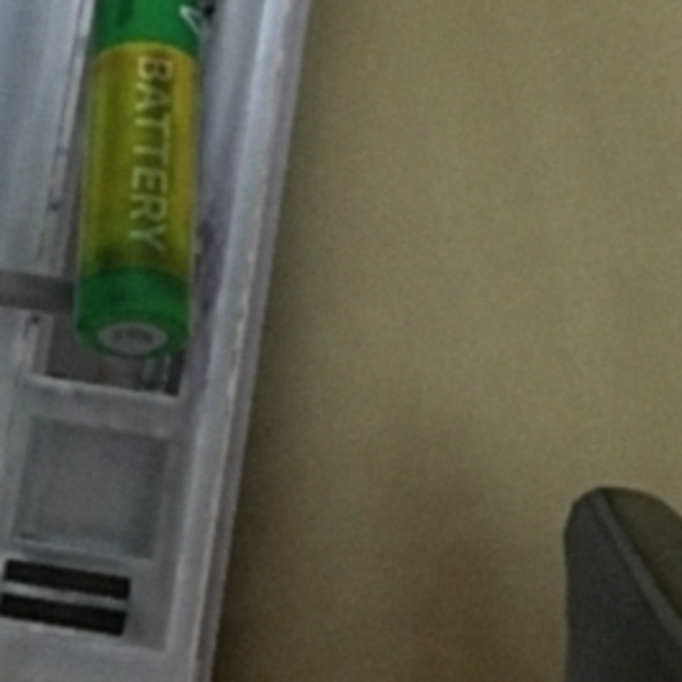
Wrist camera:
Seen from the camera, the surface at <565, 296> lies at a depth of 18 cm.
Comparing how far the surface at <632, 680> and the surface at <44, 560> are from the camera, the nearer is the surface at <632, 680>.
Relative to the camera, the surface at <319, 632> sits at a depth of 18 cm.
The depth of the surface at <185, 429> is 16 cm.
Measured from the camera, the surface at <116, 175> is 15 cm away.
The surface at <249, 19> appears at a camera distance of 16 cm.
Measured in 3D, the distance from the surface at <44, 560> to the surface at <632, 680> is 7 cm.
